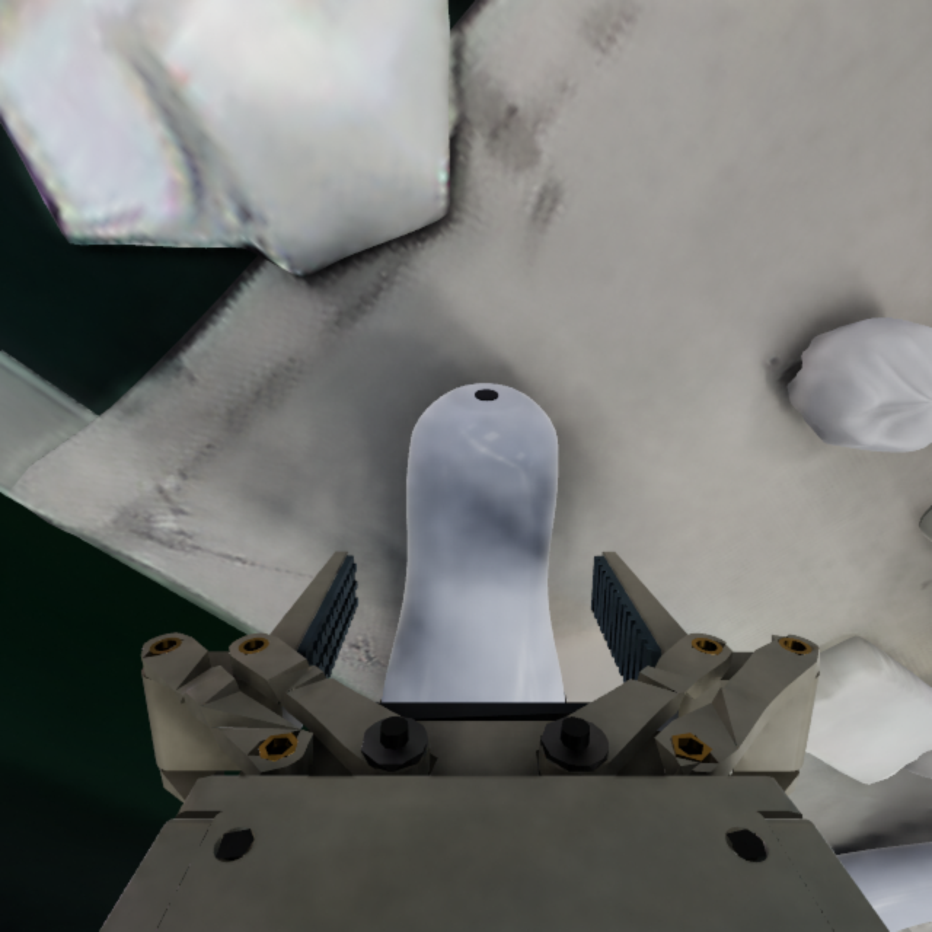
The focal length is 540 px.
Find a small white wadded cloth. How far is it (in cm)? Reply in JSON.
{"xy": [848, 389], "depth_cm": 14.9}
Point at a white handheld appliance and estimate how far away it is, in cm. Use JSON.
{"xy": [481, 558], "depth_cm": 15.5}
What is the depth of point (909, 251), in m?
0.16
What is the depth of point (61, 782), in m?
0.31
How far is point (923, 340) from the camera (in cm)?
14.4
